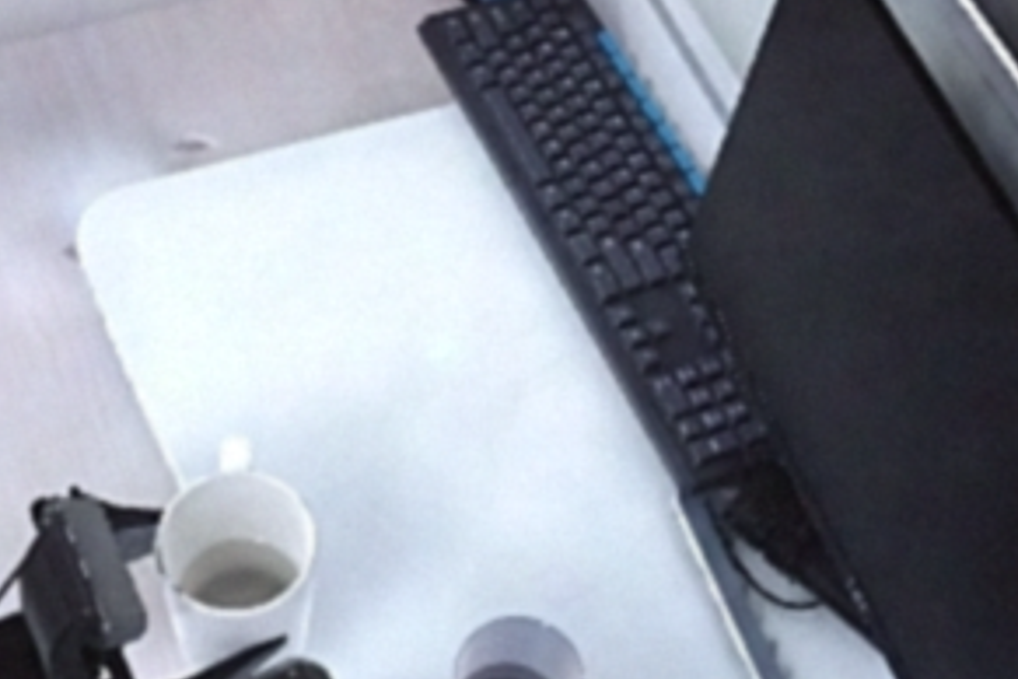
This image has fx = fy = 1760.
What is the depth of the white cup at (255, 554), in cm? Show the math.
Real size ≈ 8.4 cm
Endpoints: (157, 554), (314, 554)
Size in pixels = 314 − 157 = 157 px
Depth = focal length × real size ÷ size in pixels = 1760 × 8.4 ÷ 157 = 94.2 cm
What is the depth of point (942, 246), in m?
0.903
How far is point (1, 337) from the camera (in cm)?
126.5
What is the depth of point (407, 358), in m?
1.234
